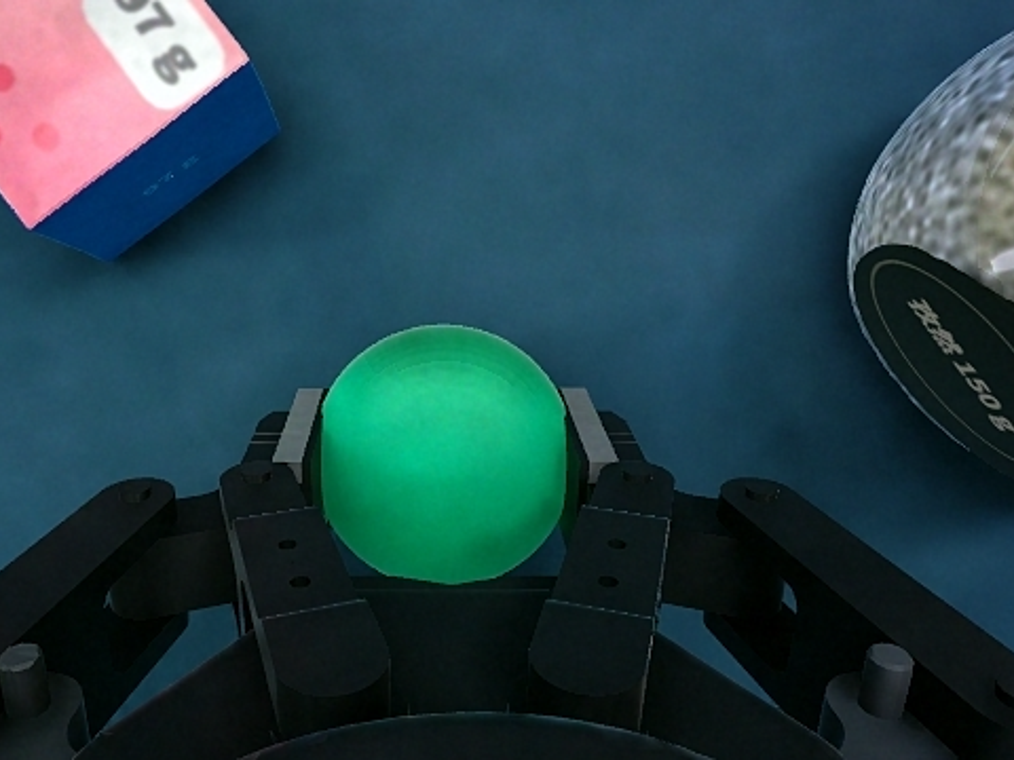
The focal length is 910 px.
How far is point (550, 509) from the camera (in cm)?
16.7
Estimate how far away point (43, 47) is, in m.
0.168
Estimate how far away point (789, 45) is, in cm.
21.6
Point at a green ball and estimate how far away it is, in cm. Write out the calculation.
Position in the image: (404, 442)
Edges: (321, 454), (566, 454)
Size in pixels = 566 - 321 = 245 px
Physical size: about 4.5 cm
Distance from the camera = focal length * physical size / size in pixels = 910 * 4.5 / 245 = 16.7 cm
